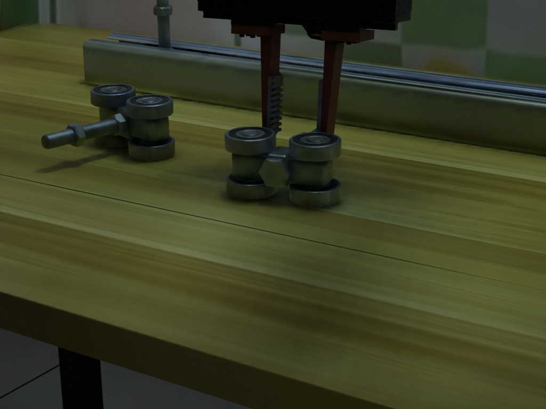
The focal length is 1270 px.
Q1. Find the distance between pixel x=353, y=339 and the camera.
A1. Looks like 25.5 inches.

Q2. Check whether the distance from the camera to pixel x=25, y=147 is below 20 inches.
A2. No.

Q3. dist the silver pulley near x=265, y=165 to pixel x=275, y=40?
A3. Around 3.8 inches, point to point.

